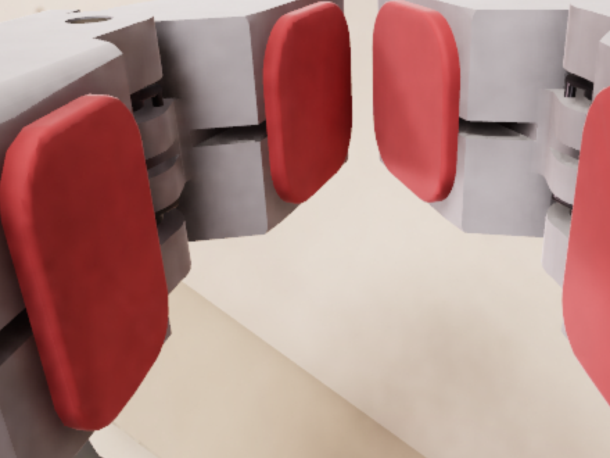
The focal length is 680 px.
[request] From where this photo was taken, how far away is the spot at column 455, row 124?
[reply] 101 mm
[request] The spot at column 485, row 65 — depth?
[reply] 95 mm
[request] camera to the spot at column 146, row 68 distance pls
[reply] 88 mm
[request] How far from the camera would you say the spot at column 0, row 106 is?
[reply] 56 mm
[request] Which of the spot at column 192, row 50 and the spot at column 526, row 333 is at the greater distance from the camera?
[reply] the spot at column 526, row 333
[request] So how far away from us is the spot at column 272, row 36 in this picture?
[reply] 102 mm
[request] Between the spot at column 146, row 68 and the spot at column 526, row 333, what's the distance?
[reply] 189 mm
